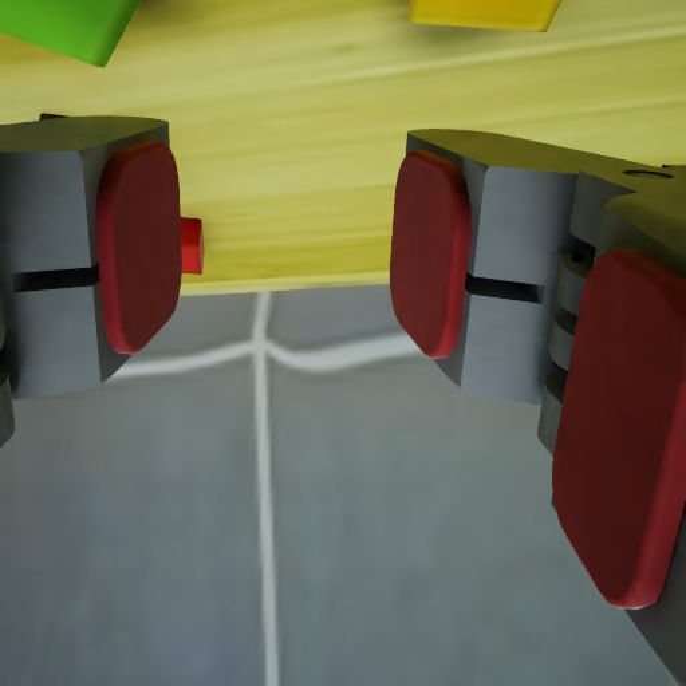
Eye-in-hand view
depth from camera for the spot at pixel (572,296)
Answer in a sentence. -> It's roughly 9.4cm from the lens.
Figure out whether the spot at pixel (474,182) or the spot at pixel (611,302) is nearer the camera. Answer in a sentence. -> That would be the spot at pixel (611,302).
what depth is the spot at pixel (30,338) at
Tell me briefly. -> Depth: 10.3cm.
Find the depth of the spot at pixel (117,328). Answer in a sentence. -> The spot at pixel (117,328) sits about 10.9cm away.
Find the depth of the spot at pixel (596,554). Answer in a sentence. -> The spot at pixel (596,554) sits about 7.1cm away.
